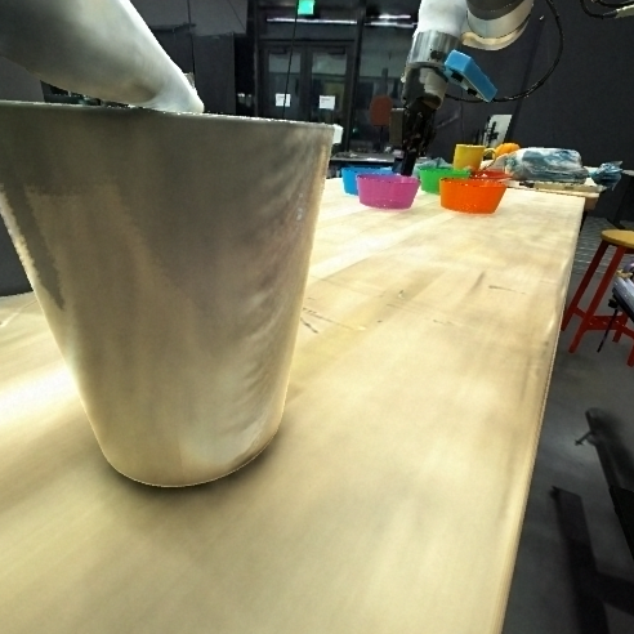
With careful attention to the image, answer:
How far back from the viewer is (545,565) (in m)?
1.064

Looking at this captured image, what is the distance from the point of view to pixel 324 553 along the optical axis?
118mm

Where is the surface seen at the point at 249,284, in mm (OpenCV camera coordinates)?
(-18, -9, 95)

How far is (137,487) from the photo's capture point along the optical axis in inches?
5.20

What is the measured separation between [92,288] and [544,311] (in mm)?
313

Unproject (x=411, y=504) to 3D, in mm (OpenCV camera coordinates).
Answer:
(34, 67, 134)

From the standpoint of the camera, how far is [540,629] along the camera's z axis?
3.062ft

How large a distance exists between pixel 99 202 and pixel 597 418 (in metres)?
2.030

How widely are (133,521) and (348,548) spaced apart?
0.071m

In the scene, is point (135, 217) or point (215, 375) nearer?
point (135, 217)

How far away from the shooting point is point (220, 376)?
0.107m

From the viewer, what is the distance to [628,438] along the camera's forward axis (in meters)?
1.509

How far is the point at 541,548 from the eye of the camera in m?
1.104

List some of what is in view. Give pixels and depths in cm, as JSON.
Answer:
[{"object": "yellow mug", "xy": [465, 152], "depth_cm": 109.7}, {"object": "orange bowl", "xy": [469, 195], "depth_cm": 62.1}, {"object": "red stool", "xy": [623, 246], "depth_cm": 177.2}, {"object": "tapered tub", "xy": [170, 394], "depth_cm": 10.4}, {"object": "pink bowl", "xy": [391, 197], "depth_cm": 61.0}]

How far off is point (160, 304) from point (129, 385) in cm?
3.0

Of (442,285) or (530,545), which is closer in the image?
(442,285)

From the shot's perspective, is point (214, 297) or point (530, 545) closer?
point (214, 297)

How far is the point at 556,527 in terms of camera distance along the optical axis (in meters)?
1.162
